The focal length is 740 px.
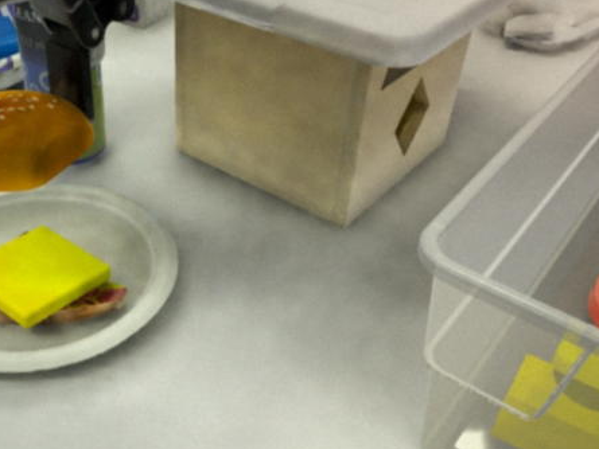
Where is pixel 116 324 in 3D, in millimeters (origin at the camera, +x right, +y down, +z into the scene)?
(-90, 50, 357)

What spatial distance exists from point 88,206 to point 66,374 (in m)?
0.125

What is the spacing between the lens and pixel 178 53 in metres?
0.475

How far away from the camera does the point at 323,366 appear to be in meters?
0.373

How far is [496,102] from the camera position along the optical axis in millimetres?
618

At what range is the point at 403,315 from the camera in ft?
1.340

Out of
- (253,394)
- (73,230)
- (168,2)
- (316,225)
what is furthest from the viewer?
(168,2)

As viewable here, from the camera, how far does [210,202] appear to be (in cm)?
47.4

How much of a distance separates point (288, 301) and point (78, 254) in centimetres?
11.7

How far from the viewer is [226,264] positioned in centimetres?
42.7

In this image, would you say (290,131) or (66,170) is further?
(66,170)

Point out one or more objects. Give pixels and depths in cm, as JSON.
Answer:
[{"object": "toy cheese", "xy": [57, 268], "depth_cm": 37.3}, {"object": "toy bun", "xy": [6, 131], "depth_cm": 28.9}]

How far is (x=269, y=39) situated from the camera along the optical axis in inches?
16.88

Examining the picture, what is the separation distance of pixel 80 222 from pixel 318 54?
172mm

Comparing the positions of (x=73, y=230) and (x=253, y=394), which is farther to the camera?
(x=73, y=230)

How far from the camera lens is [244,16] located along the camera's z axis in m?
0.357

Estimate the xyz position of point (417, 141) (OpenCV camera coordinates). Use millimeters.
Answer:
(79, -56, 512)

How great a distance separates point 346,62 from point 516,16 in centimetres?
36.7
